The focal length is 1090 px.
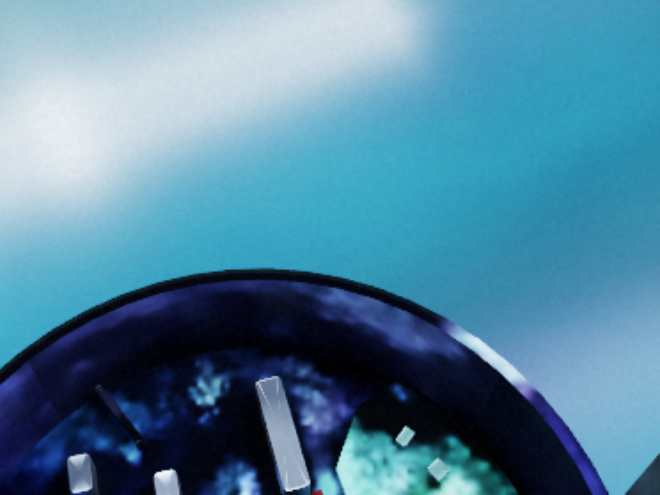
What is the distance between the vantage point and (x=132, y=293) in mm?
92

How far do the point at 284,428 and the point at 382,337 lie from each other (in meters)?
0.011

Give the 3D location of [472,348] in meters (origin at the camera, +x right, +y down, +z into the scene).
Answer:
(0.012, 0.008, 0.090)

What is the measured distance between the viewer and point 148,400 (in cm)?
9.8

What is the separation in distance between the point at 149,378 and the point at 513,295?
98 mm

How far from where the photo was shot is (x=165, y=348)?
0.099m

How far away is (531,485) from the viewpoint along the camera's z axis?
0.094 metres

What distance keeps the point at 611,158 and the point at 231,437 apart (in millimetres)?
124

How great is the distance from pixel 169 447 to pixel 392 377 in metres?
0.021

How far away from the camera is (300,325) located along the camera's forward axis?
9.8 cm

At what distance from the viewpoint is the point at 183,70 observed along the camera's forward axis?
21.6cm

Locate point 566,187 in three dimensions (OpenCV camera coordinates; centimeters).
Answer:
(4.2, -1.1, 19.7)

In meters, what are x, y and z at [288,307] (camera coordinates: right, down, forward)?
(-0.004, 0.005, 0.096)

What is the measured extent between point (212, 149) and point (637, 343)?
0.272ft

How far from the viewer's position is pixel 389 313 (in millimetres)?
93

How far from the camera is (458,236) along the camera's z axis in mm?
192

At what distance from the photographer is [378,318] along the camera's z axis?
0.094 m

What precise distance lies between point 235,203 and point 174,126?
0.073ft
